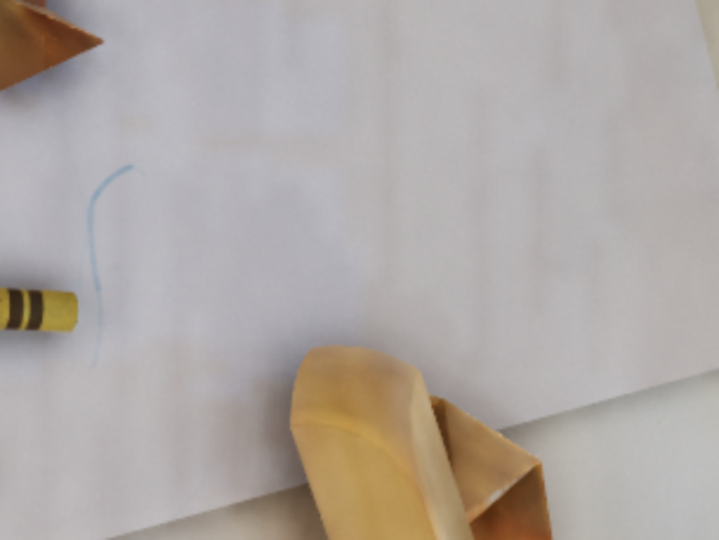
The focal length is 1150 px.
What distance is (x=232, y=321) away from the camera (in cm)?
25.6

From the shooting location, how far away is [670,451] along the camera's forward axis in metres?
0.33

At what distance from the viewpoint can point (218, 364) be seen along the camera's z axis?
0.25 m

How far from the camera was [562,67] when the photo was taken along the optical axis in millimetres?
329

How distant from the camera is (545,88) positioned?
1.061ft

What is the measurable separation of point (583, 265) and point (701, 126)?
0.236 ft

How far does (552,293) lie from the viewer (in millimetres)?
309

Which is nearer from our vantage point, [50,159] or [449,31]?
[50,159]

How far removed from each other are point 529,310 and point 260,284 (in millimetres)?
79

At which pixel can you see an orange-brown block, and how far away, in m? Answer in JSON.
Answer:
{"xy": [517, 512], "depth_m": 0.271}

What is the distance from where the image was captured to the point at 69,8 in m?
0.25

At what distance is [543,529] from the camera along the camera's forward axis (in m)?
0.27

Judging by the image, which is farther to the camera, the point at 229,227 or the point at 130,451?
the point at 229,227

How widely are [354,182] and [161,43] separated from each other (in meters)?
0.06

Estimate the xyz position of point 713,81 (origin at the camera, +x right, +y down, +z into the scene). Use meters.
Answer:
(0.110, -0.059, 0.363)

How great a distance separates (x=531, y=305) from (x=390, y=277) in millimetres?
45

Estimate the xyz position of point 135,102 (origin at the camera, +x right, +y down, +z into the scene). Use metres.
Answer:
(-0.049, -0.037, 0.255)

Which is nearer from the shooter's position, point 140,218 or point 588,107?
point 140,218
